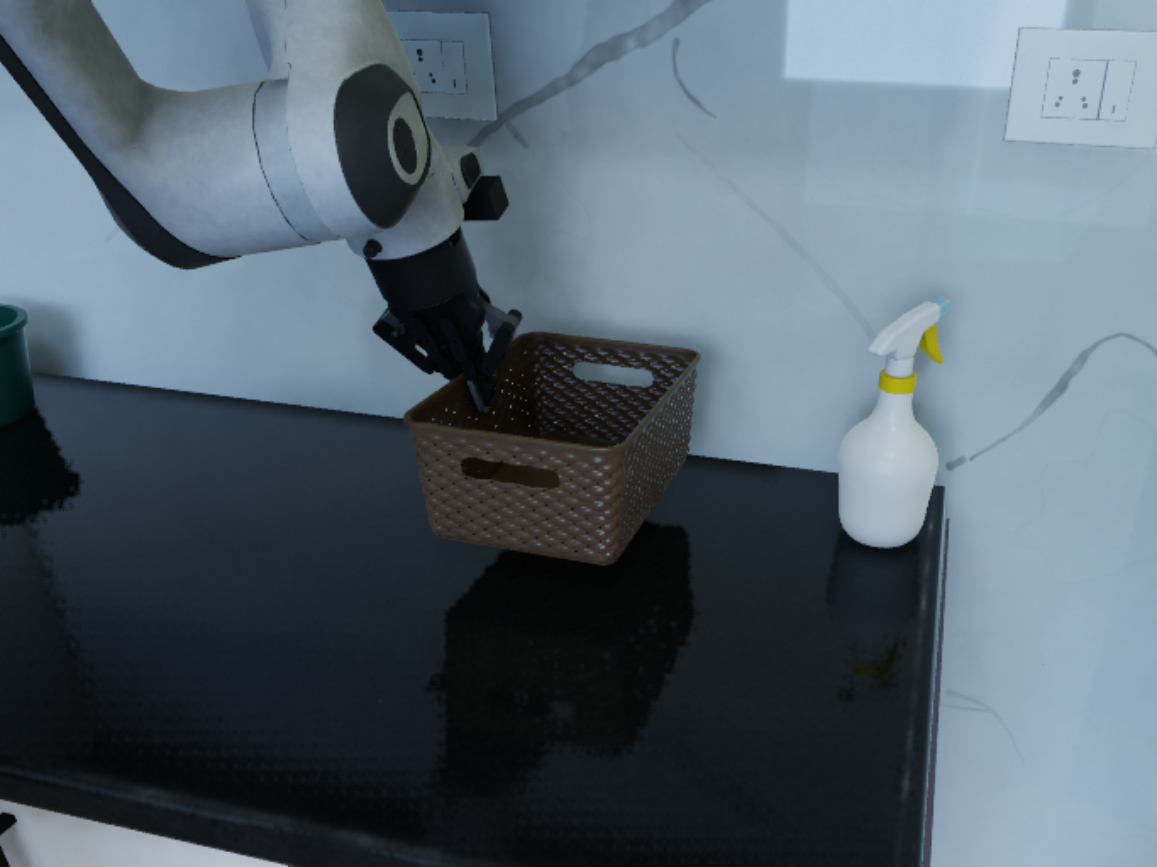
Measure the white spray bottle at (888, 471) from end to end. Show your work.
Actual size: about 13.7 cm
Endpoints: (888, 393), (888, 546)
Apparent size = 546 - 393 = 153 px
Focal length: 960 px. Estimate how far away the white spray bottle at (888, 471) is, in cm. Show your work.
Depth = focal length * actual size / apparent size = 960 * 13.7 / 153 = 86.0 cm
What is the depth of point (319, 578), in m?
0.790
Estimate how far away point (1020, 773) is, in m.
1.111
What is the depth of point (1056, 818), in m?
1.128
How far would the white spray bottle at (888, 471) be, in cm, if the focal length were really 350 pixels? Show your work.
Depth = focal length * actual size / apparent size = 350 * 13.7 / 153 = 31.3 cm
